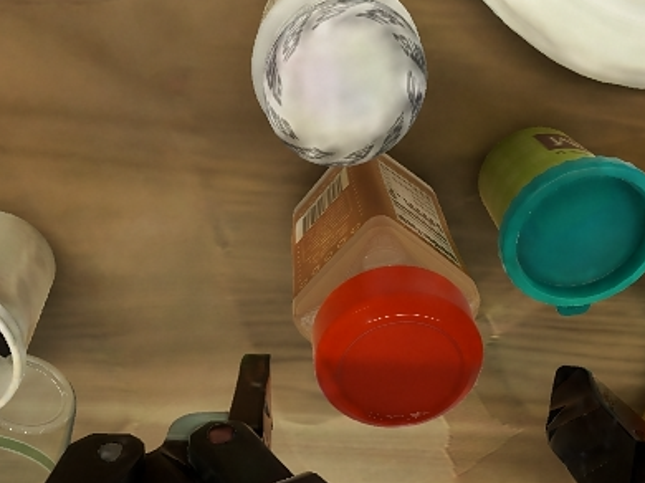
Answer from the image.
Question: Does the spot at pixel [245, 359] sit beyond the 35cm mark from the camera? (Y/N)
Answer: N.

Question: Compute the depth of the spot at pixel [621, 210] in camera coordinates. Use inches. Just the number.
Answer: 8.3

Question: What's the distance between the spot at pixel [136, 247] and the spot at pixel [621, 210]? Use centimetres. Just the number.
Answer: 18.2

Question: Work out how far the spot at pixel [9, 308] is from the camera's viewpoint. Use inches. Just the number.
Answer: 8.3

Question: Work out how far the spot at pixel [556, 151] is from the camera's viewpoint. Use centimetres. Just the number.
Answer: 22.0

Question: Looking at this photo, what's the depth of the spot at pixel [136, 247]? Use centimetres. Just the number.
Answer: 26.3

